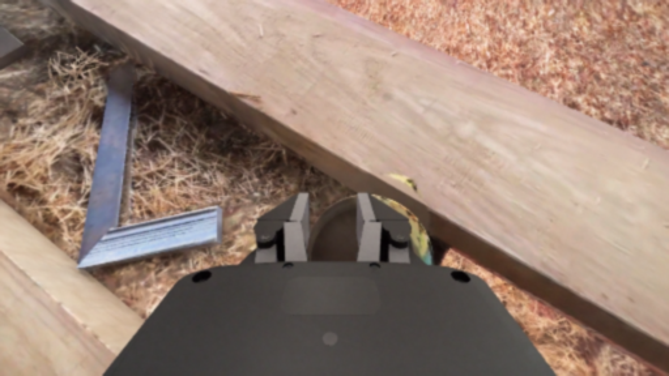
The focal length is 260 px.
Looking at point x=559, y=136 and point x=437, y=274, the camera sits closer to point x=437, y=274.
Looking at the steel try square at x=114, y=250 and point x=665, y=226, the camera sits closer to point x=665, y=226.
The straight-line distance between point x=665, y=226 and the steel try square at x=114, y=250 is 51 cm.
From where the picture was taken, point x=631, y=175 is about 23 cm away.
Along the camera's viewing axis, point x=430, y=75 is 28 cm out.
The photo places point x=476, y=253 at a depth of 24 cm.
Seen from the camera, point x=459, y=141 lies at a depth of 25 cm.
